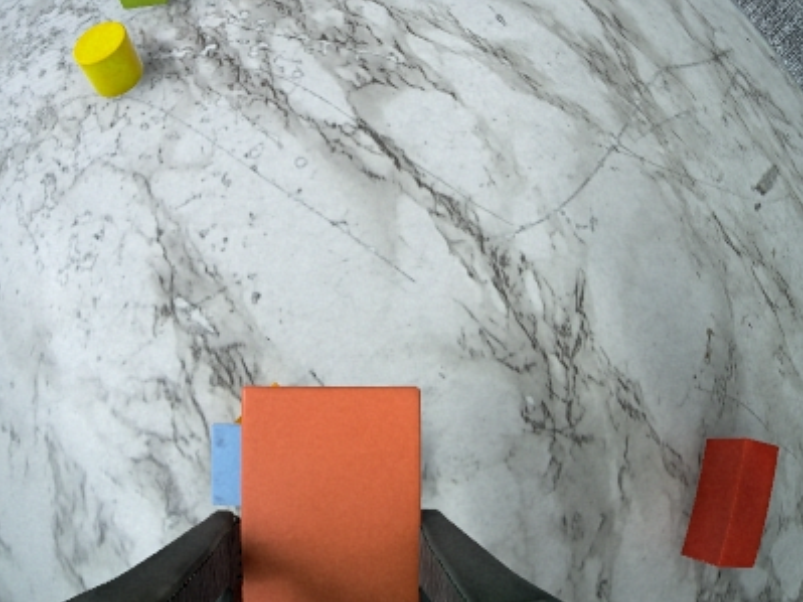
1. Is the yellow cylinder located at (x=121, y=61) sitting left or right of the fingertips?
left
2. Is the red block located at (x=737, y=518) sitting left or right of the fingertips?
right
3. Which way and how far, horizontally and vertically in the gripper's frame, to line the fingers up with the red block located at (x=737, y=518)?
right: 0.178 m and down: 0.068 m
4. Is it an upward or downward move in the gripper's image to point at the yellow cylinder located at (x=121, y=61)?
up
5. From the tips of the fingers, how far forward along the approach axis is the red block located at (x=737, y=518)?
0.054 m
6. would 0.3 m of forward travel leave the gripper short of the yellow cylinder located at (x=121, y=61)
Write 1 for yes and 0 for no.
0
